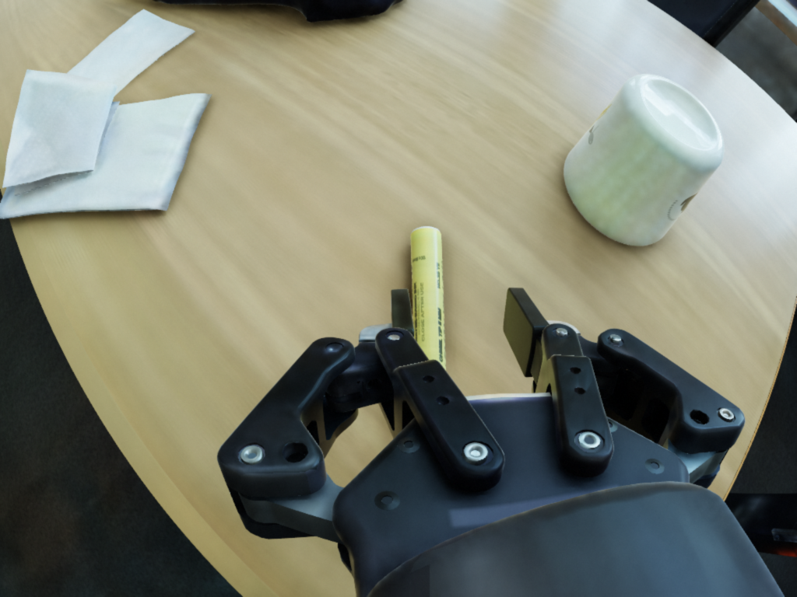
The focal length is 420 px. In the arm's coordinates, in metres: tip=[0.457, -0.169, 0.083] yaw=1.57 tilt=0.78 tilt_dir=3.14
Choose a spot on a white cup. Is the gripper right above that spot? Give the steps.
White cup: pixel (661, 169)
Spot straight below the gripper: (442, 333)
Gap right in the picture ≈ 0.127 m
Gap up in the picture ≈ 0.075 m
Picture right, in the arm's axes = (cos(yaw), sin(yaw)) = (cos(1.57), sin(1.57)) = (0.001, 1.000)
Picture up, in the arm's axes = (-sin(yaw), cos(yaw)) = (-1.000, 0.001)
Move = gap right × picture right + gap up × picture up = 0.127 × (0.001, 1.000) + 0.075 × (-1.000, 0.001) = (-0.075, 0.127) m
Target = tip + move = (0.457, -0.169) + (-0.075, 0.127) = (0.382, -0.042) m
Length of the move = √((-0.075)² + 0.127²) = 0.147 m
Lined up (within 0.02 m)? 0.147 ≥ 0.02, so no
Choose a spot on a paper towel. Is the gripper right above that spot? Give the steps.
Paper towel: pixel (55, 137)
Spot straight below the gripper: (442, 333)
Gap right in the picture ≈ -0.311 m
Gap up in the picture ≈ 0.163 m
Picture right, in the arm's axes = (cos(yaw), sin(yaw)) = (cos(1.57), sin(1.57)) = (0.001, 1.000)
Picture up, in the arm's axes = (-sin(yaw), cos(yaw)) = (-1.000, 0.001)
Move = gap right × picture right + gap up × picture up = -0.311 × (0.001, 1.000) + 0.163 × (-1.000, 0.001) = (-0.163, -0.311) m
Target = tip + move = (0.457, -0.169) + (-0.163, -0.311) = (0.294, -0.480) m
Length of the move = √((-0.163)² + (-0.311)²) = 0.351 m
Lined up (within 0.02 m)? 0.351 ≥ 0.02, so no
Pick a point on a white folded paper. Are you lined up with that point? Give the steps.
White folded paper: pixel (134, 53)
Spot straight below the gripper: (442, 333)
Gap right in the picture ≈ -0.291 m
Gap up in the picture ≈ 0.297 m
Picture right, in the arm's axes = (cos(yaw), sin(yaw)) = (cos(1.57), sin(1.57)) = (0.001, 1.000)
Picture up, in the arm's axes = (-sin(yaw), cos(yaw)) = (-1.000, 0.001)
Move = gap right × picture right + gap up × picture up = -0.291 × (0.001, 1.000) + 0.297 × (-1.000, 0.001) = (-0.297, -0.291) m
Target = tip + move = (0.457, -0.169) + (-0.297, -0.291) = (0.160, -0.460) m
Length of the move = √((-0.297)² + (-0.291)²) = 0.416 m
Lined up (within 0.02 m)? 0.416 ≥ 0.02, so no
